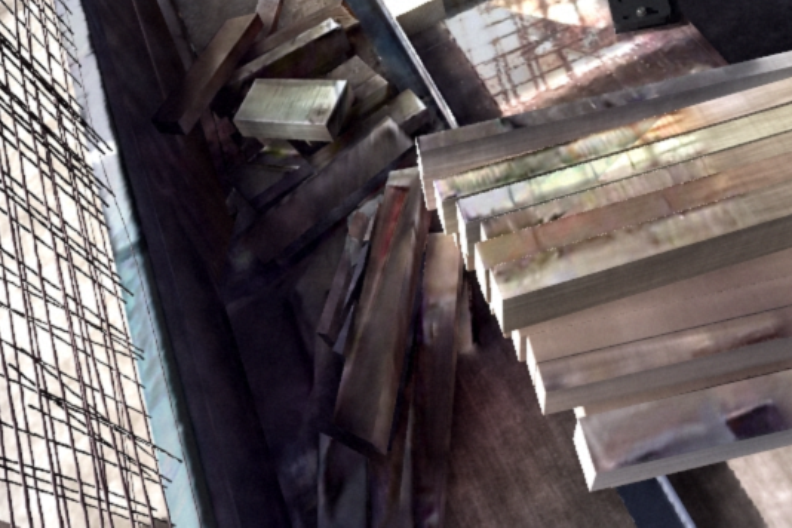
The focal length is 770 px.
Side to side, the width of the offcut board located at (404, 209) is about 6.0 centimeters.
Out of the wooden offcut located at (380, 89) and the plank located at (512, 175), closest to the camera is the plank.
Comparing the offcut board located at (404, 209) with the pale wooden block located at (416, 14), the nearer to the camera is the offcut board.
